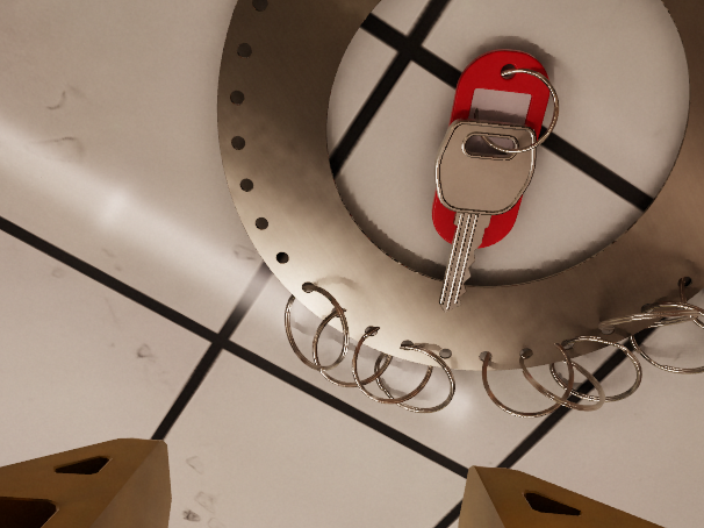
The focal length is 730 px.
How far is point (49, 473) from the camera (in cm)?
8.0
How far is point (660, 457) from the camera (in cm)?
22.7
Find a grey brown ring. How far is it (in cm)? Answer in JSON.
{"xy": [317, 9], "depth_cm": 16.7}
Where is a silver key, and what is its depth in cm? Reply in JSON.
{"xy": [487, 136], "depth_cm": 17.5}
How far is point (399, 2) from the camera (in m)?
0.169
